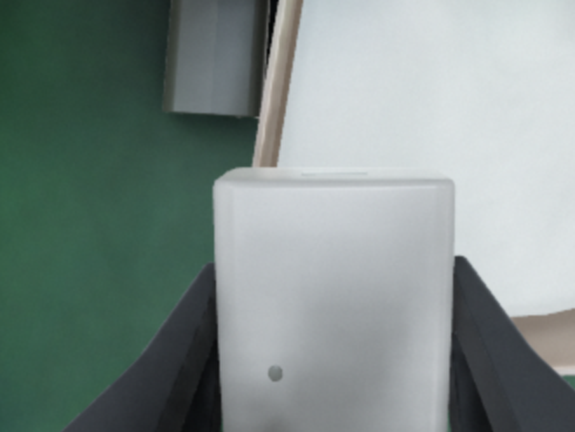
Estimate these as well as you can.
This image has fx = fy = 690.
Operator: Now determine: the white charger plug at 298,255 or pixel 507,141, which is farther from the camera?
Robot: pixel 507,141
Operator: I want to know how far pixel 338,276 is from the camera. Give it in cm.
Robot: 12.3 centimeters
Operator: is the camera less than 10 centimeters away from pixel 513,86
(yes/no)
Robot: no
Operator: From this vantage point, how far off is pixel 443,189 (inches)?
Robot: 4.7 inches
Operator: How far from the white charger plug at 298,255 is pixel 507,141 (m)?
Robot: 0.113 meters
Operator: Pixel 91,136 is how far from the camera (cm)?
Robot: 39.1 centimeters
